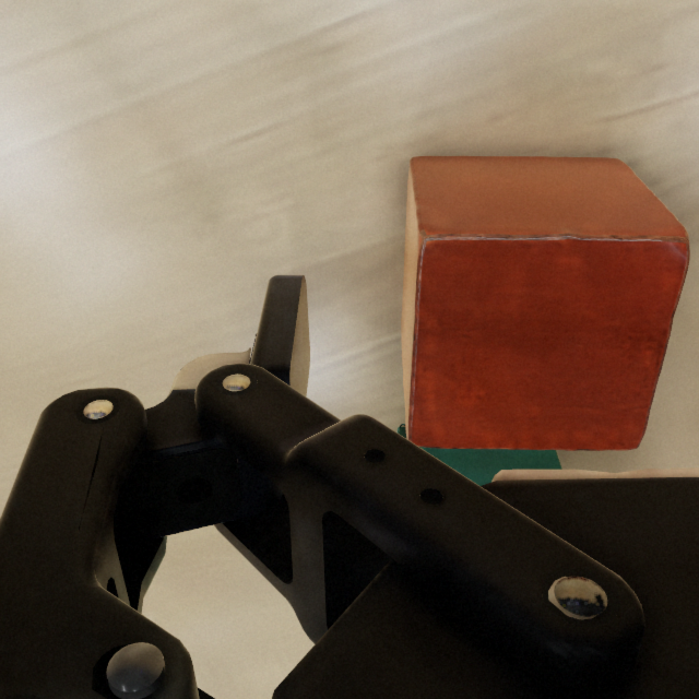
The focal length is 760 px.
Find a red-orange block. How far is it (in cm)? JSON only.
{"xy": [552, 310], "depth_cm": 14.6}
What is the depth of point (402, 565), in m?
0.08
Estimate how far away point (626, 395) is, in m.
0.16
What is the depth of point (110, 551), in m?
0.09
